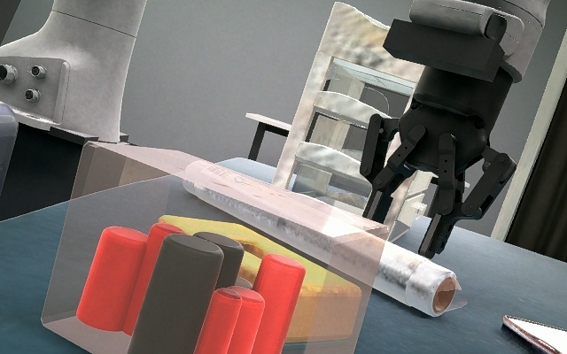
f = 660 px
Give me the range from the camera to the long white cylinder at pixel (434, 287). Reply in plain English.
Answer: That's 18.5 in.
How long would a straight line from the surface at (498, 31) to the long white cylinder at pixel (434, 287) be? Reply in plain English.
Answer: The distance is about 8.3 in.
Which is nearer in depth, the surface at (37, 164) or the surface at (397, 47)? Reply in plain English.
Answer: Pretty sure it's the surface at (397, 47).
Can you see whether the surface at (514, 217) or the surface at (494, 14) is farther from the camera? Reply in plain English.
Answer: The surface at (514, 217) is more distant.
